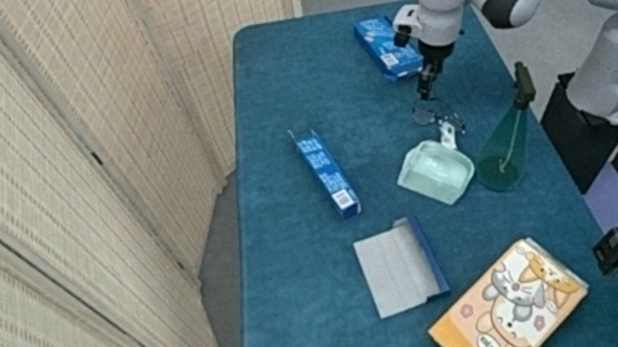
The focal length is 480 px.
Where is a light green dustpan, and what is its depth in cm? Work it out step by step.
Location: (441, 165)
Opposite edges: (412, 149), (473, 172)
Apparent size = √((473 - 412)² + (172 - 149)²) = 65 px
Actual size ≈ 14.4 cm
Depth = focal length × actual size / apparent size = 480 × 14.4 / 65 = 106.3 cm
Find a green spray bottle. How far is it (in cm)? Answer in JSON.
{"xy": [496, 167], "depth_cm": 98.8}
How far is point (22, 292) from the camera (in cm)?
49.9
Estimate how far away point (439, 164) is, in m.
1.110
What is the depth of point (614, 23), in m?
1.036
